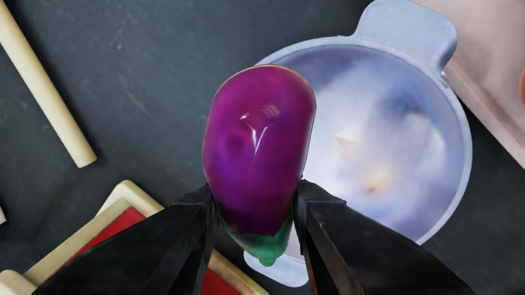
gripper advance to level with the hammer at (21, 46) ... 11.7 cm
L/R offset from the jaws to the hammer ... 15.7 cm left
